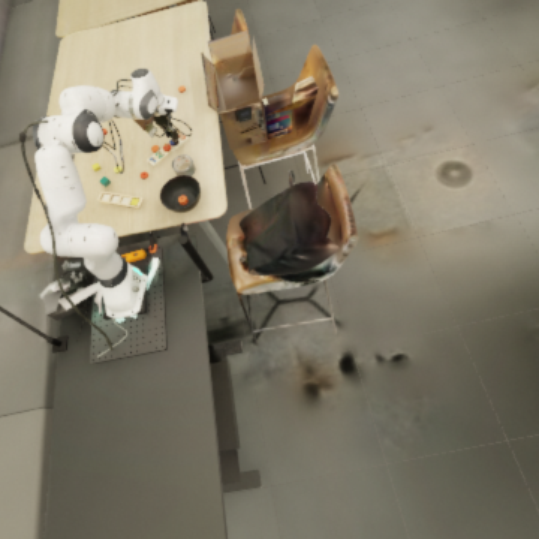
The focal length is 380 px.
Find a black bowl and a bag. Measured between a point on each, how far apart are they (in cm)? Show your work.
Black bowl: at (192, 187), depth ≈ 162.7 cm
Bag: at (288, 240), depth ≈ 153.9 cm
Offset across the image ≈ 45.8 cm
Depth offset = 162.7 - 153.9 = 8.8 cm
Straight-line distance = √(offset across the image² + depth offset²) = √(45.8² + 8.8²) = 46.6 cm
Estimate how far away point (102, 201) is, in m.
1.68
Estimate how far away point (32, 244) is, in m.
1.67
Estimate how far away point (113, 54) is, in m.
2.15
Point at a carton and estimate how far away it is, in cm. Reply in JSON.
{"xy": [243, 77], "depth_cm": 204.5}
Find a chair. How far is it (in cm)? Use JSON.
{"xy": [331, 195], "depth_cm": 160.1}
